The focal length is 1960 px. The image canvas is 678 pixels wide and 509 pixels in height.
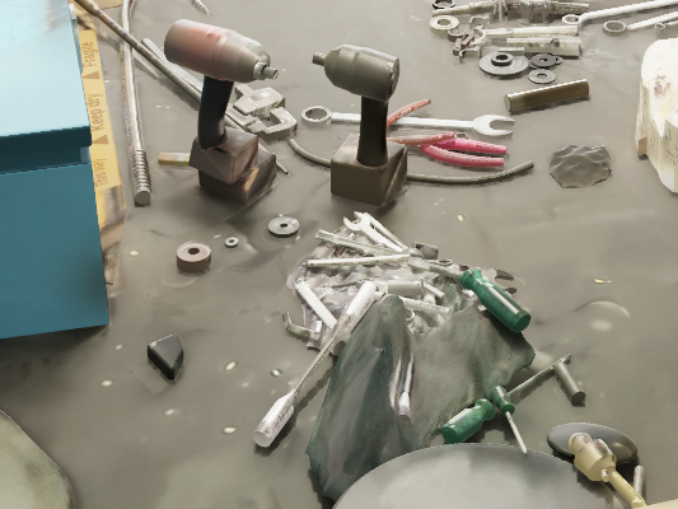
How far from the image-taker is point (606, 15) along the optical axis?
11.862 ft

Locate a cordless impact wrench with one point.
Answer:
(232, 167)

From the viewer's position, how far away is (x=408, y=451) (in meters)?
2.63

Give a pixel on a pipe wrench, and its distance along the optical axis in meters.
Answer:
(249, 121), 3.307 meters

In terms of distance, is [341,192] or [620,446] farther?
[341,192]

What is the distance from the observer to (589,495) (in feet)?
8.27

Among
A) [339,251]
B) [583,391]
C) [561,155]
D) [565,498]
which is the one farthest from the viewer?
[561,155]

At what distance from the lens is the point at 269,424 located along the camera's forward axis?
2650 millimetres

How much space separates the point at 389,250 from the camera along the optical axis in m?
2.95

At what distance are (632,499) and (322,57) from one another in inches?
35.65

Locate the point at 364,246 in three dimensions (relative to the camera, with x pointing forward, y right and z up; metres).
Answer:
(2.976, 0.039, 0.013)

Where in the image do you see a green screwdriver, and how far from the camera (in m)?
(450, 434), 2.638 m

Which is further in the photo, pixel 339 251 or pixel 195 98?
pixel 195 98

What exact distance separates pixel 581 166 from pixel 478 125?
0.21 meters

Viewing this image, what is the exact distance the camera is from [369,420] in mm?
2637

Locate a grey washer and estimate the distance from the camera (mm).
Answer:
(289, 230), 3063 mm

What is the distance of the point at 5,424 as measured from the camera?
2682 millimetres

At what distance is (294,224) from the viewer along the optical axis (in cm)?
307.7

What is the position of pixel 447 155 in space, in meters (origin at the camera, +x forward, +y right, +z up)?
(3.219, 0.177, 0.161)

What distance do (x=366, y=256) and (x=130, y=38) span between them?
794 millimetres

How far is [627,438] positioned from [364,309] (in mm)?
436
